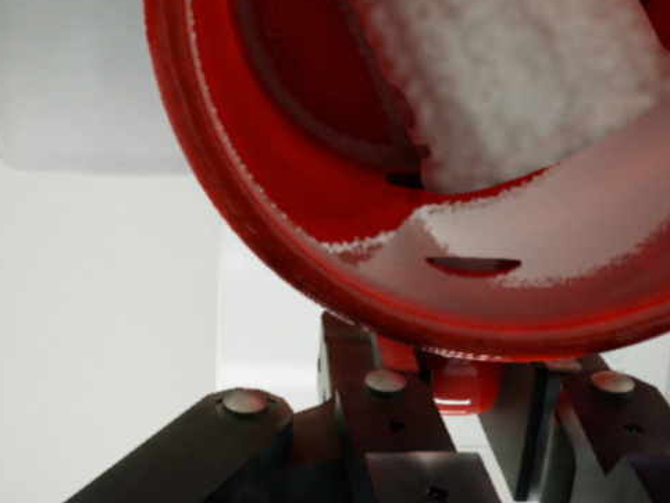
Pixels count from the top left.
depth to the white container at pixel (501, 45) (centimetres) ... 15.0
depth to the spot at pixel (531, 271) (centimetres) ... 14.1
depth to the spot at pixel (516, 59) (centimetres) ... 15.0
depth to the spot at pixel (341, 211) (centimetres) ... 15.0
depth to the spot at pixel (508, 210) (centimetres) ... 16.9
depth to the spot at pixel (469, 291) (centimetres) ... 13.3
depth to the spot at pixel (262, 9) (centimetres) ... 18.6
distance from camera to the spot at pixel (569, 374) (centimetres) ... 13.6
